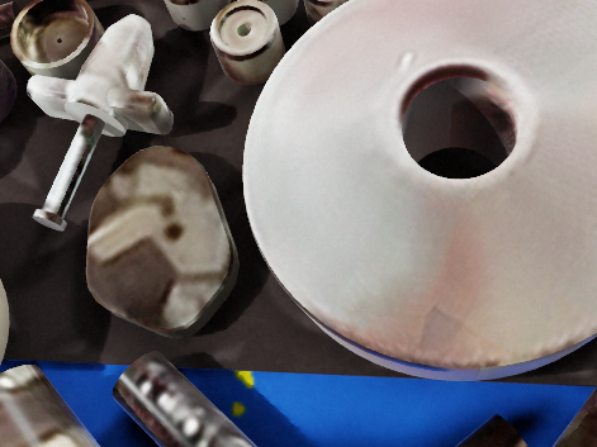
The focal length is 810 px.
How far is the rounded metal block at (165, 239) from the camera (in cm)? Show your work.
Real size ~ 5.0 cm
Edge pixels: (129, 321), (199, 163)
Size in pixels = sqrt((199 - 129)**2 + (321 - 163)**2) = 173 px
Depth = focal length * real size / size in pixels = 810 * 5.0 / 173 = 23.4 cm
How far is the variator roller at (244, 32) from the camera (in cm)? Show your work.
Real size ~ 2.5 cm
Edge pixels: (235, 1), (259, 83)
Size in pixels = sqrt((259 - 235)**2 + (83 - 1)**2) = 85 px
Depth = focal length * real size / size in pixels = 810 * 2.5 / 85 = 23.8 cm
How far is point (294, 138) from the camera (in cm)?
21.0
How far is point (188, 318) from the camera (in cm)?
22.4
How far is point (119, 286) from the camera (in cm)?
23.2
